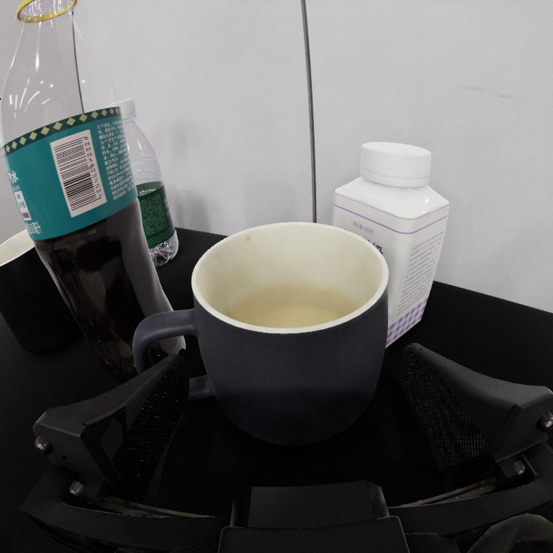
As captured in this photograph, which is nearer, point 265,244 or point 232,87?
point 265,244

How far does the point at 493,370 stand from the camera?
0.494 ft

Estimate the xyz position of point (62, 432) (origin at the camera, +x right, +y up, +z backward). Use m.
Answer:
(-0.053, -0.039, -0.049)

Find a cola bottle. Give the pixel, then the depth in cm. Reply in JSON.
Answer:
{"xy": [57, 112], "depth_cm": 7.2}

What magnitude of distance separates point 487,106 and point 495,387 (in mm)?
199

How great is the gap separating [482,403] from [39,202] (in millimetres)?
168

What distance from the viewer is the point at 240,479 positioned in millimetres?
118

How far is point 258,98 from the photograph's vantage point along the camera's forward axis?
228 millimetres

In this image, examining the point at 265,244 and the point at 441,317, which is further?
the point at 441,317

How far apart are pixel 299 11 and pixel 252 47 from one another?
5.5 centimetres

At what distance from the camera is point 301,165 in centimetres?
24.9

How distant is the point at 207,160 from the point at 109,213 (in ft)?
0.708

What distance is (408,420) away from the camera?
5.34 inches

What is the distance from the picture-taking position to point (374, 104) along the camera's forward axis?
188 mm

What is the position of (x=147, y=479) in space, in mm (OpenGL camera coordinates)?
(-44, -70, -74)

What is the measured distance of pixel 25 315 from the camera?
161 mm

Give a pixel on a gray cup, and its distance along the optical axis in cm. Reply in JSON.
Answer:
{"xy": [277, 308], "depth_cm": 18.3}

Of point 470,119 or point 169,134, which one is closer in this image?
point 470,119

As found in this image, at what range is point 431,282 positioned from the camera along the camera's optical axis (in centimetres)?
17.7
